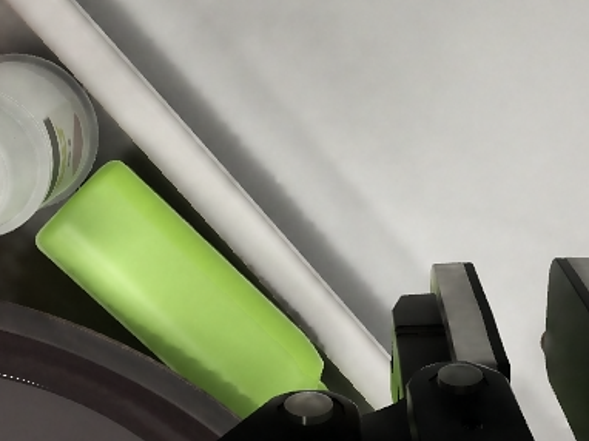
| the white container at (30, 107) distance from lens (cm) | 26.6 |
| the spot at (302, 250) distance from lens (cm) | 32.7 |
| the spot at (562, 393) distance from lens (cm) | 16.1 |
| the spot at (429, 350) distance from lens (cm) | 14.3 |
